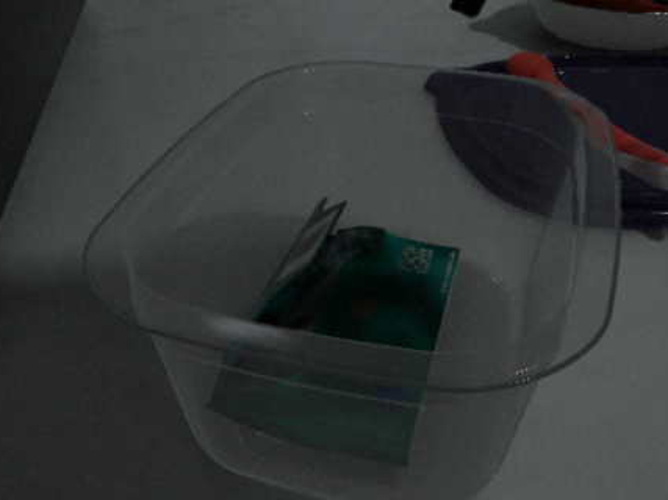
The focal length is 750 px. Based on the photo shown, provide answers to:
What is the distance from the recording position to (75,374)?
0.227m

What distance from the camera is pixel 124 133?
0.369 metres

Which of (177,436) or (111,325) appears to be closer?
(177,436)

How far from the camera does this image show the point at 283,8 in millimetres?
544

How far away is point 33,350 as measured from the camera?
0.236 m

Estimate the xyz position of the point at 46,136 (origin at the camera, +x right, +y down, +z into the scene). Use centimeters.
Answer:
(-14.1, -5.6, 36.6)

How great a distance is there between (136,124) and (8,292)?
0.142 metres

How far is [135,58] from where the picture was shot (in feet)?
1.504

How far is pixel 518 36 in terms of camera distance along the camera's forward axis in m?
0.487

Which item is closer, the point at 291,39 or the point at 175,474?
the point at 175,474

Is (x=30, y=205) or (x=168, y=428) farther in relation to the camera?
(x=30, y=205)

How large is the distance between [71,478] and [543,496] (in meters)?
0.121

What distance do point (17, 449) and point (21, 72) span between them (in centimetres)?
19.7

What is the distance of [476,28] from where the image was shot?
50.2cm

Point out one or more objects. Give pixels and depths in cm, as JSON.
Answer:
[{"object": "round dish", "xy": [634, 25], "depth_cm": 43.8}, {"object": "spoon", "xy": [639, 163], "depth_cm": 30.3}]

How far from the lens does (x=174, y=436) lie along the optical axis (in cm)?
20.6

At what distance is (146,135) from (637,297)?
23.6 centimetres

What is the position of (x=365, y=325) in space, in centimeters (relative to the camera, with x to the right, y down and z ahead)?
(0.9, 2.2, 22.0)
